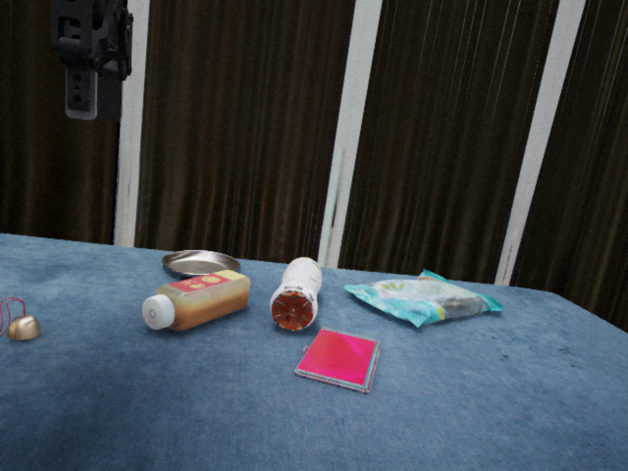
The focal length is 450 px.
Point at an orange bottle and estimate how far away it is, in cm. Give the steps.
Position in the image: (227, 287)
Opposite edges: (199, 276), (213, 318)
Size in the image = √((213 − 199)² + (318 − 276)²) = 44 px
True size ≈ 5.8 cm
Depth = focal length × true size / size in the image = 450 × 5.8 / 44 = 59.3 cm
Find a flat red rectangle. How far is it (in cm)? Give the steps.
Position in the image: (360, 356)
Opposite edges: (307, 350), (375, 367)
Size in the image = √((375 − 307)² + (367 − 350)²) = 70 px
True size ≈ 8.1 cm
Depth = focal length × true size / size in the image = 450 × 8.1 / 70 = 52.1 cm
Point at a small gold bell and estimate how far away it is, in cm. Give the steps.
Position in the image: (24, 326)
Opposite edges: (20, 299), (20, 339)
Size in the image = 339 − 299 = 40 px
True size ≈ 4.1 cm
Depth = focal length × true size / size in the image = 450 × 4.1 / 40 = 46.1 cm
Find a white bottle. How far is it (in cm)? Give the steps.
Position in the image: (295, 295)
Opposite edges: (280, 285), (316, 303)
Size in the image = √((316 − 280)² + (303 − 285)²) = 40 px
True size ≈ 5.3 cm
Depth = focal length × true size / size in the image = 450 × 5.3 / 40 = 59.6 cm
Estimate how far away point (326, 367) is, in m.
0.491
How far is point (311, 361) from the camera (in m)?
0.500
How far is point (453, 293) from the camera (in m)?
0.732
